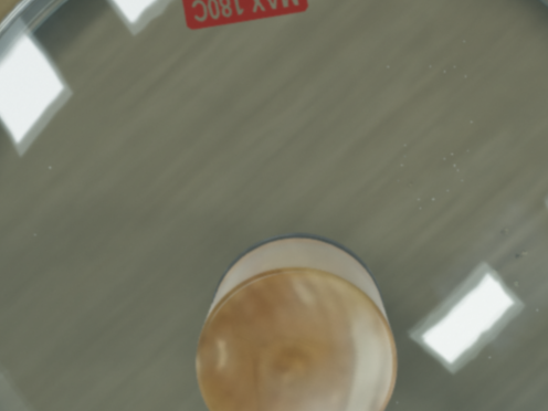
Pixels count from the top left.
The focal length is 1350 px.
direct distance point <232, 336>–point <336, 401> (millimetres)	22
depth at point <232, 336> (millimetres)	241
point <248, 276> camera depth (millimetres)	242
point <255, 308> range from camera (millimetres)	239
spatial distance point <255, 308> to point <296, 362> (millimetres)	12
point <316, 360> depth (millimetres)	240
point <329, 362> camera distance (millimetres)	241
